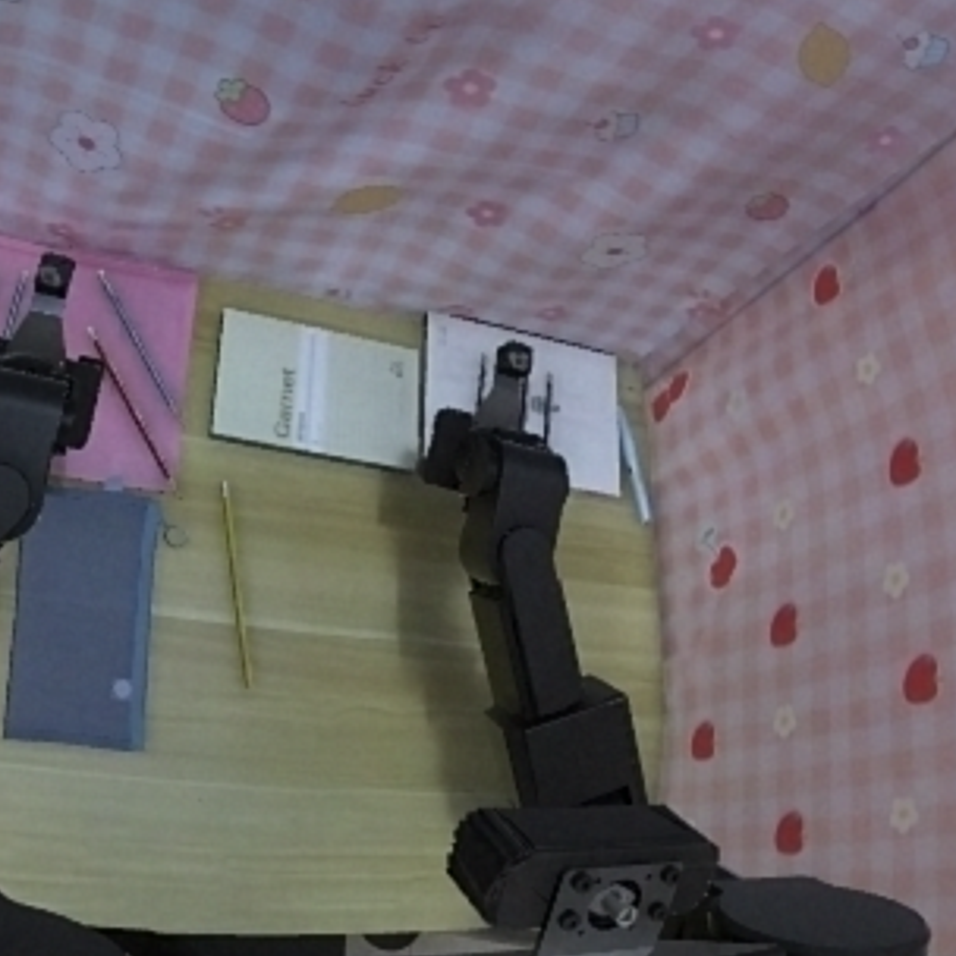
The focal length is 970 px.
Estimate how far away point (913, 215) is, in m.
0.773
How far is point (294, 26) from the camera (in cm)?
64.7
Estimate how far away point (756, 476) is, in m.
0.934
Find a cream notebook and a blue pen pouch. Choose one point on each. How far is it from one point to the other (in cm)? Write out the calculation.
Cream notebook: at (309, 391), depth: about 94.4 cm
Blue pen pouch: at (89, 573), depth: about 79.8 cm
Difference in the image plane: about 24.0 cm
Depth difference = 94.4 - 79.8 = 14.6 cm
Distance = sqrt(difference in the image plane^2 + depth difference^2) = sqrt(24.0^2 + 14.6^2) = 28.1 cm
